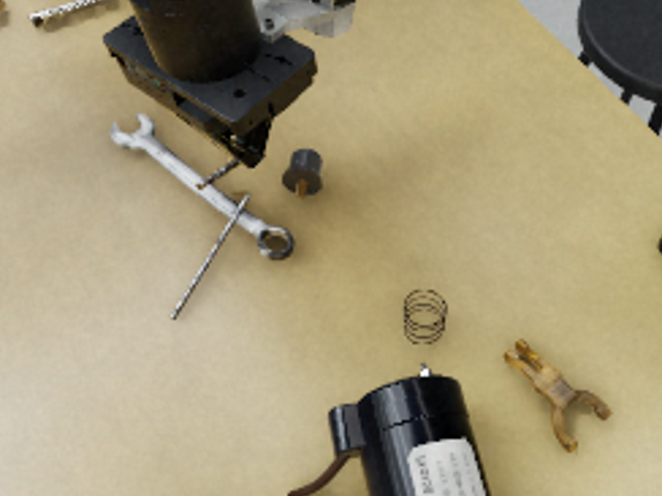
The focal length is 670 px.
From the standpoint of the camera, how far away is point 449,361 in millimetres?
421

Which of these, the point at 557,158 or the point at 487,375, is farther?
the point at 557,158

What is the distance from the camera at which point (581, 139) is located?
503 mm

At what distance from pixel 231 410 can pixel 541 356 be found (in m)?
0.19

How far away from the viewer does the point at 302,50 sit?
0.38m

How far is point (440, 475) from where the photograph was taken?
326 mm

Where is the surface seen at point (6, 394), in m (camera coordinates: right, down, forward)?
(-0.185, 0.086, 0.441)

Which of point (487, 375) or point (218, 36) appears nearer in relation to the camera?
point (218, 36)

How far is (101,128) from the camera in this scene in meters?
0.54

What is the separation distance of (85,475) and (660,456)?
33.2 cm

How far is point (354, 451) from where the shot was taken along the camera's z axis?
13.97 inches

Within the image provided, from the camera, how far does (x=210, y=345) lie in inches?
17.49

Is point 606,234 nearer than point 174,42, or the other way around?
point 174,42

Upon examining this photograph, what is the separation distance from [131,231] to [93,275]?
3.8 centimetres

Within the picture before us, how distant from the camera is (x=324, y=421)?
0.41m

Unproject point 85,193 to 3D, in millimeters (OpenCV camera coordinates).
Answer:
(-166, -38, 514)

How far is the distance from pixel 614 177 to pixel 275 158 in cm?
25.7
